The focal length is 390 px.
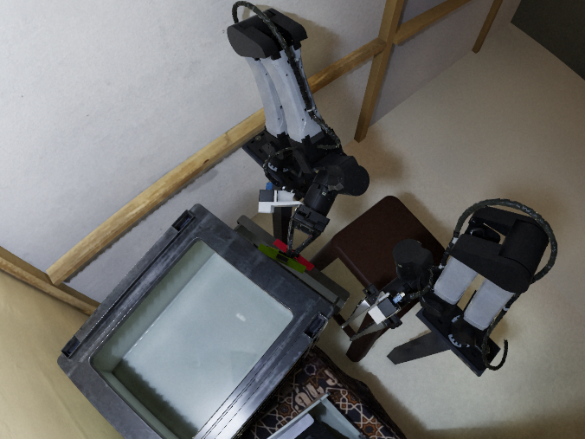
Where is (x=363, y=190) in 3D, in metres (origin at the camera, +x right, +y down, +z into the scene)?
(0.130, -0.054, 0.715)

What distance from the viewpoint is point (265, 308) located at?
30.23 inches

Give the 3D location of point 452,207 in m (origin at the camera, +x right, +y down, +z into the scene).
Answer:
(0.671, -0.049, 1.562)

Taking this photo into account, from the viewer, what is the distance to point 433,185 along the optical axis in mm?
1603

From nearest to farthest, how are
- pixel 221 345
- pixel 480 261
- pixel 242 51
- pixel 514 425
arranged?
pixel 480 261 → pixel 242 51 → pixel 221 345 → pixel 514 425

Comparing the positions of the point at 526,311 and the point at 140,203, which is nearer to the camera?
the point at 140,203

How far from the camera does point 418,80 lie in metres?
1.738

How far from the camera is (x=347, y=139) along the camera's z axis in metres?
1.645

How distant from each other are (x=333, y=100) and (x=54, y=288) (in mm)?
1032

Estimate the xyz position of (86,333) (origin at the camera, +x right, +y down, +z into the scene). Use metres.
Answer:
(-0.337, 0.188, 0.567)

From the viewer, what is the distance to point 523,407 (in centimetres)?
121.1

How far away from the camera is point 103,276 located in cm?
104.6

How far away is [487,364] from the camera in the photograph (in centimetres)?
66.2

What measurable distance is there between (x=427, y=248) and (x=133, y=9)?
2.879ft

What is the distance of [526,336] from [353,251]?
36.56 inches

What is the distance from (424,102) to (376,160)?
46.0 cm

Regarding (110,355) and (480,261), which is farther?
(110,355)

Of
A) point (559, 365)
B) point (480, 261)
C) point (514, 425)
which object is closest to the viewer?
point (480, 261)

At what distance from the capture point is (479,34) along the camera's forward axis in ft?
6.158

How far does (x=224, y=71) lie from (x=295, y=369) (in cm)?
69.8

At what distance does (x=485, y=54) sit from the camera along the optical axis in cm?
199.5

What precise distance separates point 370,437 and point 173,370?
0.489 m
